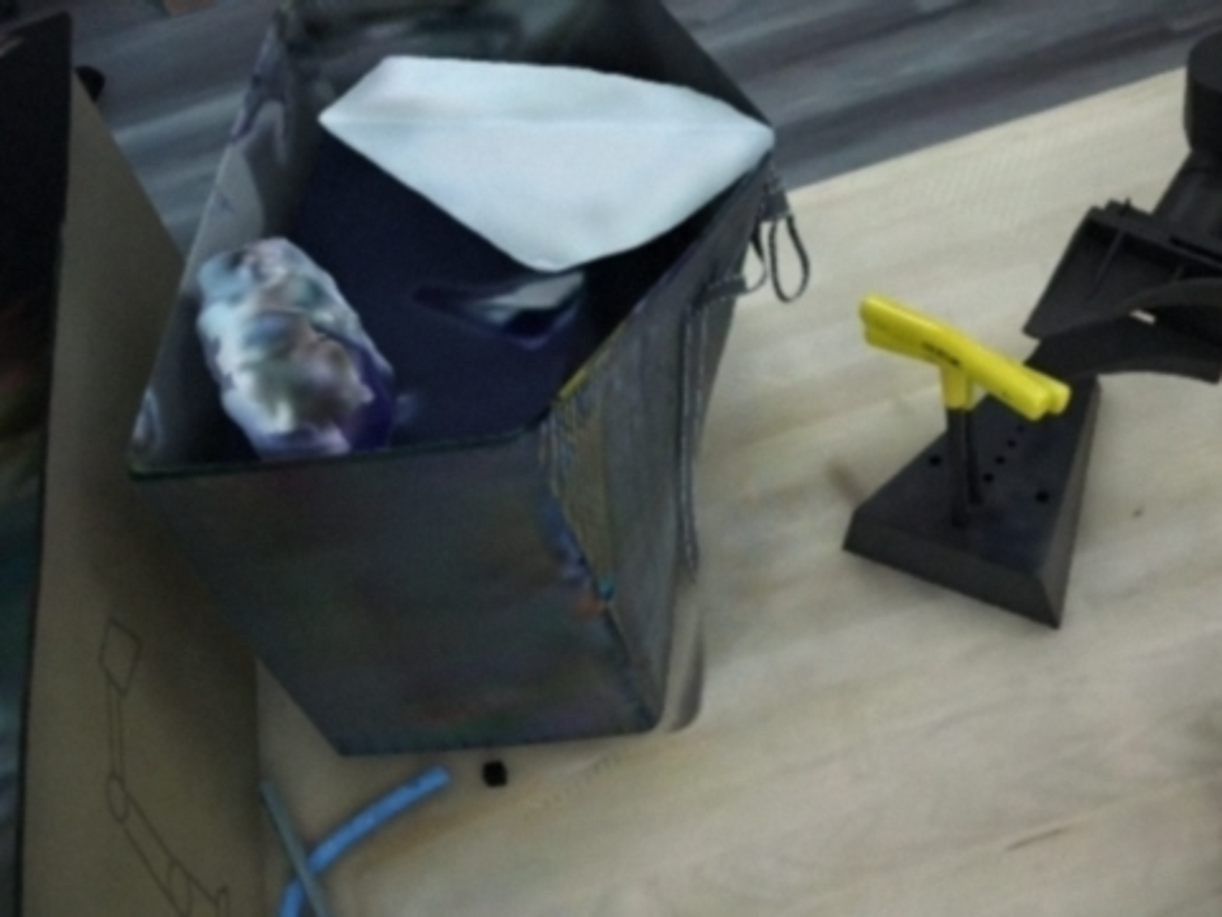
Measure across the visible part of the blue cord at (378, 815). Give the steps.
Real span ≈ 10.0 cm
Edges: (310, 864), (444, 769)
Span in pixels = √((444 − 310)² + (864 − 769)²) = 164 px
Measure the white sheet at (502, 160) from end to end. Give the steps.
Real span ≈ 22.3 cm
Edges: (336, 137), (719, 191)
Span in pixels = √((719 − 336)² + (191 − 137)²) = 387 px
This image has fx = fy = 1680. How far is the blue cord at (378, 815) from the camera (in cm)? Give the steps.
Distance from the camera = focal length × real span ÷ span in pixels = 1680 × 10.0 ÷ 164 = 102.4 cm
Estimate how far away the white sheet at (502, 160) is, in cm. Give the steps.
Distance from the camera = focal length × real span ÷ span in pixels = 1680 × 22.3 ÷ 387 = 96.8 cm
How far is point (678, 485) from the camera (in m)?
1.050
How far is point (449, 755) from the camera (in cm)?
109.2
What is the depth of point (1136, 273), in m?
0.957
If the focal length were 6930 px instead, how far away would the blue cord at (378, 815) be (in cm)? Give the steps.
Distance from the camera = focal length × real span ÷ span in pixels = 6930 × 10.0 ÷ 164 = 422.6 cm
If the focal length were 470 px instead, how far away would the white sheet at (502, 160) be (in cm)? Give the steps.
Distance from the camera = focal length × real span ÷ span in pixels = 470 × 22.3 ÷ 387 = 27.1 cm
